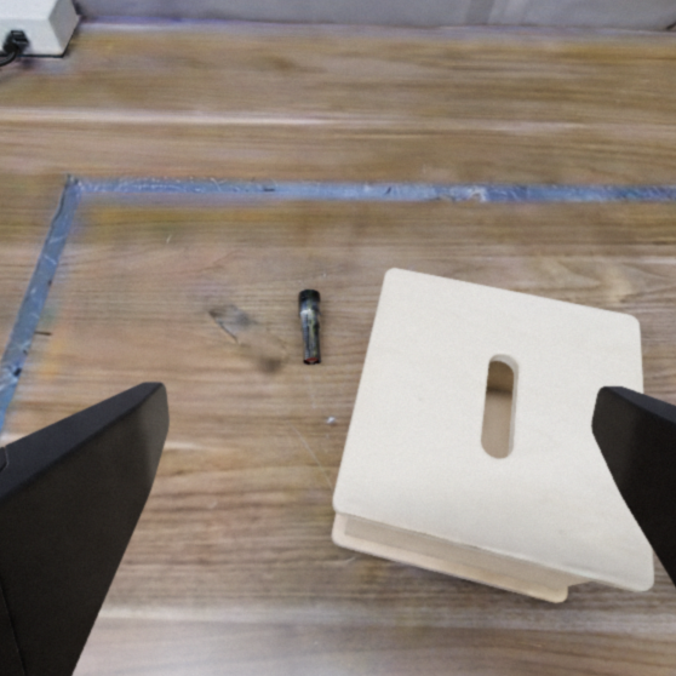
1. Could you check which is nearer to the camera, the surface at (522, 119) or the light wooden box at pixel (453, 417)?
the light wooden box at pixel (453, 417)
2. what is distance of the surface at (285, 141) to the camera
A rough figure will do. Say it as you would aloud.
fifty-four centimetres
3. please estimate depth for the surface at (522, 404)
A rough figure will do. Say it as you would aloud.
twenty-nine centimetres
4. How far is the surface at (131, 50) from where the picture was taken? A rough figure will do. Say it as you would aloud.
sixty-one centimetres
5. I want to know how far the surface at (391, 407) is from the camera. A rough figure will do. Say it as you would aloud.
twenty-nine centimetres
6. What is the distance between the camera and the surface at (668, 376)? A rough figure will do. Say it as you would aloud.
forty-three centimetres
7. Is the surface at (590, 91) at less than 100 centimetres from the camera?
yes
